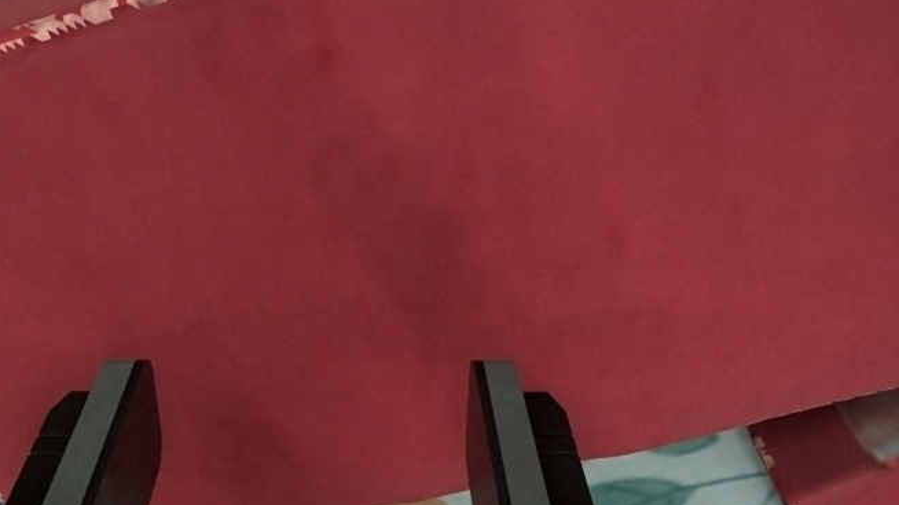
1. Sideways adjustment for the surface at column 664, row 337 in millimetres?
right by 64 mm
2. Sideways adjustment for the surface at column 238, row 36 in millimetres?
left by 11 mm
3. Determine if the surface at column 890, row 68 is positioned left of the end effector. Return a boolean.
false
4. After going 10 mm forward, am I still short of the surface at column 890, row 68? Return a boolean.
true
